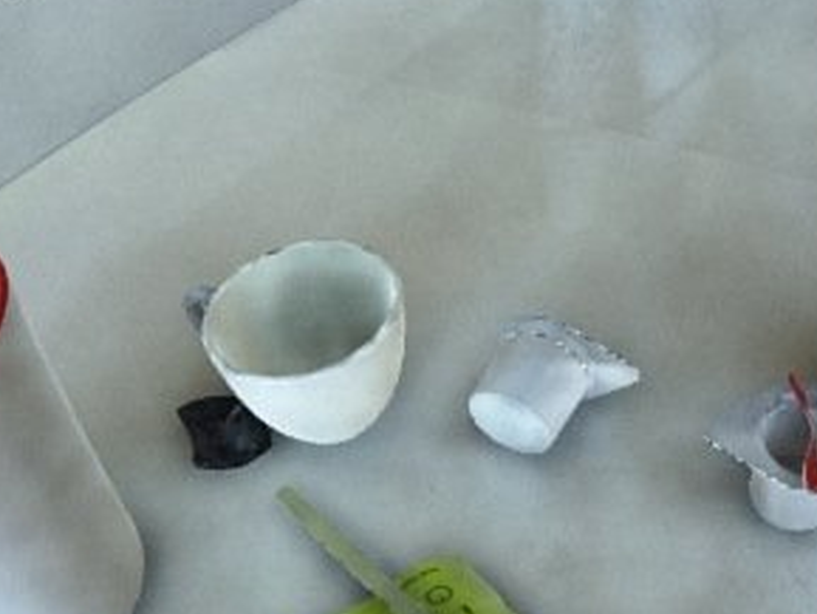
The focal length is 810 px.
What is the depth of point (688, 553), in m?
0.206
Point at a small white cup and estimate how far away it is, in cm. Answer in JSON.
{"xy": [301, 355], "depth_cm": 27.8}
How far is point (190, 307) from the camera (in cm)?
27.1
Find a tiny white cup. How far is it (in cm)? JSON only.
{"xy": [784, 445], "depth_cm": 22.0}
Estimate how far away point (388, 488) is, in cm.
24.3
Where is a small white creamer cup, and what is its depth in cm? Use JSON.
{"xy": [518, 400], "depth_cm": 22.7}
